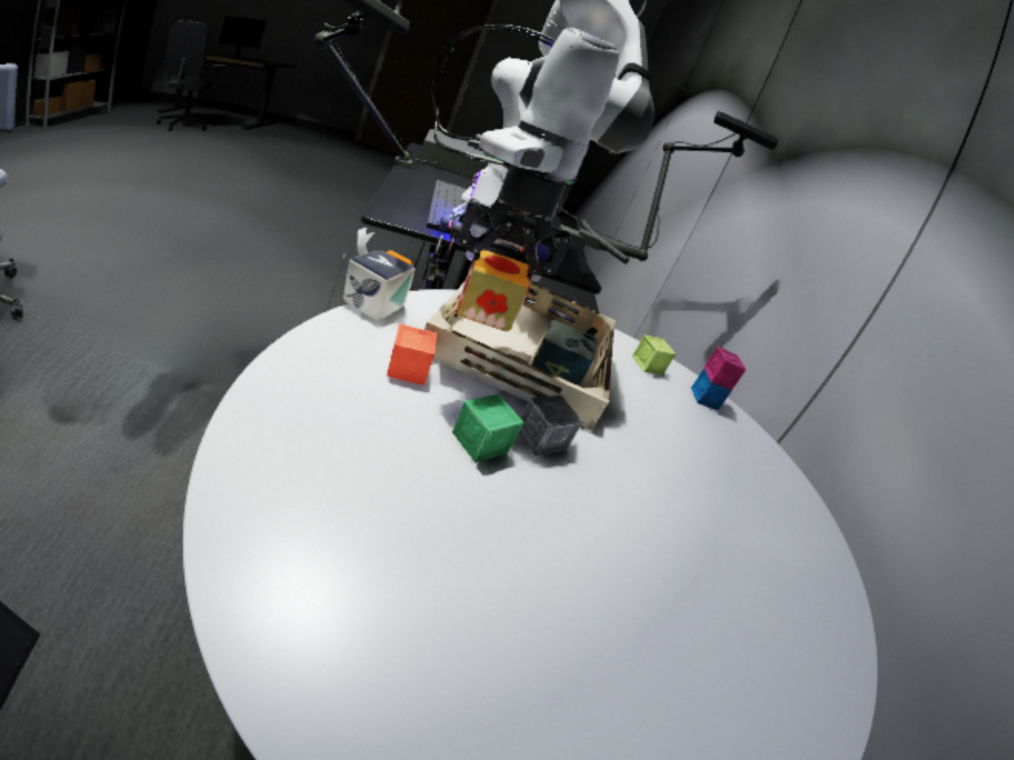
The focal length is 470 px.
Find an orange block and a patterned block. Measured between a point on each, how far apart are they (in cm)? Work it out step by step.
Orange block: at (413, 357), depth ≈ 60.9 cm
Patterned block: at (494, 297), depth ≈ 61.0 cm
Gap in the image plane ≈ 13.2 cm
Depth gap = 61.0 - 60.9 = 0.1 cm
Distance = √(gap in the image plane² + depth gap²) = √(13.2² + 0.1²) = 13.2 cm
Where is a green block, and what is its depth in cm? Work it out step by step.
Pixel: (490, 437)
Edge pixels: (461, 445), (510, 408)
Apparent size = √((510 - 461)² + (445 - 408)²) = 61 px
True size ≈ 7.4 cm
Depth = focal length · true size / apparent size = 470 · 7.4 / 61 = 57.0 cm
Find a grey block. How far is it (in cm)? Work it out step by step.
Pixel: (560, 428)
Edge pixels: (548, 397), (553, 452)
Apparent size = √((553 - 548)² + (452 - 397)²) = 55 px
True size ≈ 7.3 cm
Depth = focal length · true size / apparent size = 470 · 7.3 / 55 = 62.4 cm
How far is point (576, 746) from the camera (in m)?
0.305
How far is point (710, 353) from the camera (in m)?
1.536
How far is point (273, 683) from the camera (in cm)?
27.2
